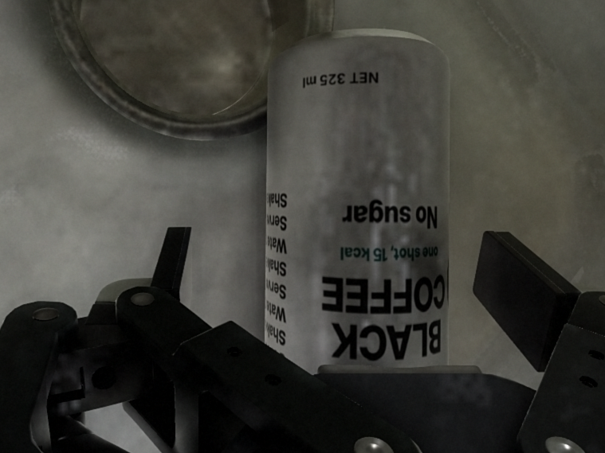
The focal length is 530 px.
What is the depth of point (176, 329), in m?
0.099
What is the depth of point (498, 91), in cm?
22.5
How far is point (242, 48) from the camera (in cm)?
23.1
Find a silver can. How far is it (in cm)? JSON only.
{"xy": [369, 193], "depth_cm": 14.3}
